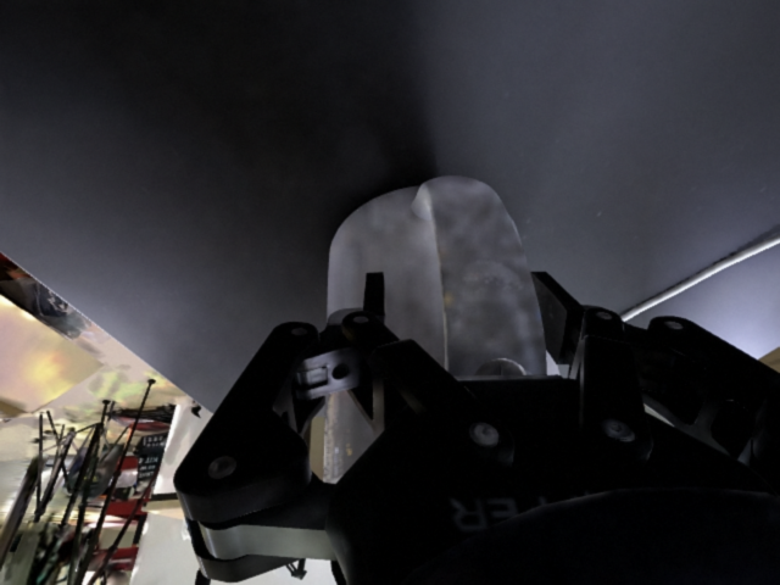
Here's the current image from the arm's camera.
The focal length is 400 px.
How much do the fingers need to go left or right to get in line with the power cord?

24.7 cm to the right

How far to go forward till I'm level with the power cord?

approx. 10.7 cm

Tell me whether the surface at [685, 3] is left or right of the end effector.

right

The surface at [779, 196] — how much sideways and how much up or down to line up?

22.8 cm to the right / 1.8 cm up

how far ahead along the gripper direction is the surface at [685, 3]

approx. 3.9 cm

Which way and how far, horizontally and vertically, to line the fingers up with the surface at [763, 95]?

16.2 cm to the right / 7.6 cm up

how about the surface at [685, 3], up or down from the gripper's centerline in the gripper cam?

up

